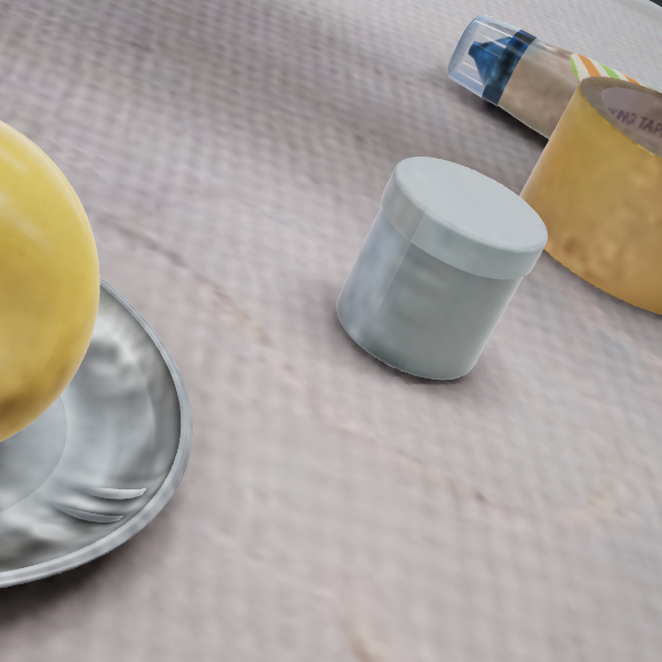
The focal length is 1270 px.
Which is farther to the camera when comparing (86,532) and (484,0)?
(484,0)

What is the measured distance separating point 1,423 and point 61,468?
0.038 meters

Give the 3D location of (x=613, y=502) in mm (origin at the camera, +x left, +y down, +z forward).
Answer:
(-81, 49, 364)

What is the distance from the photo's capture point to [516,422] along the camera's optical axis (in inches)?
14.96

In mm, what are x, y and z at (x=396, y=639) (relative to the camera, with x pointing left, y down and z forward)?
(-14, 68, 281)

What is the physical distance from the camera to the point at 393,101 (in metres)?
0.574

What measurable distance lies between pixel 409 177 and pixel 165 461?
5.03 inches

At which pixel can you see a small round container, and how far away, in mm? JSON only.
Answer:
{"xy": [453, 321], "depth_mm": 366}

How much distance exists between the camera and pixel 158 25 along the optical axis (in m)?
0.535

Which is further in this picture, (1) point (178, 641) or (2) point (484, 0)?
(2) point (484, 0)

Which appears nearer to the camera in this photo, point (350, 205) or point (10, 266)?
point (10, 266)

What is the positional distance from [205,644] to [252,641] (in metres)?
0.011

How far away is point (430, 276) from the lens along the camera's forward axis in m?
0.359

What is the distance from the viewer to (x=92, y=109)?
443mm

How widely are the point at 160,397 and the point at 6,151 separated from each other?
0.082 m

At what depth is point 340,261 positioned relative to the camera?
0.422m

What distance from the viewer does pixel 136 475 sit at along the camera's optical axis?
0.280 m

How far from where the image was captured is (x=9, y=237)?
23.1 centimetres
